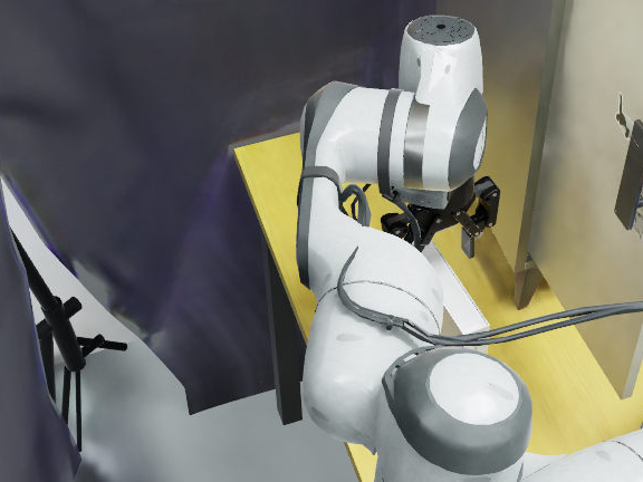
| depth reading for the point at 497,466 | 98 centimeters |
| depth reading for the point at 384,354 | 107 centimeters |
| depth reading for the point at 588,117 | 148 centimeters |
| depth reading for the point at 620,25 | 134 centimeters |
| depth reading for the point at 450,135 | 129 centimeters |
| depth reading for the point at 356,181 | 135 centimeters |
